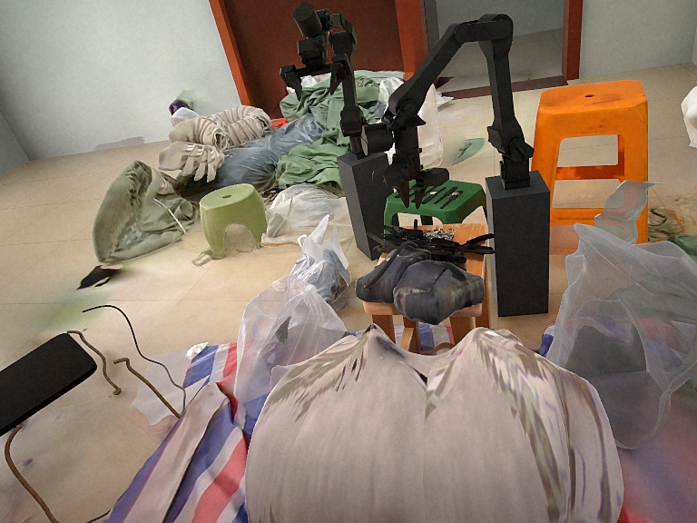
* **deeper object, the plastic bag at (324, 275) vs the olive cloth at (142, 198):** the olive cloth
* **deeper object, the orange plastic stool at (597, 101) vs the green plastic stool at (251, 206):** the green plastic stool
* **the olive cloth at (142, 198) width, estimated:** 1.2 feet
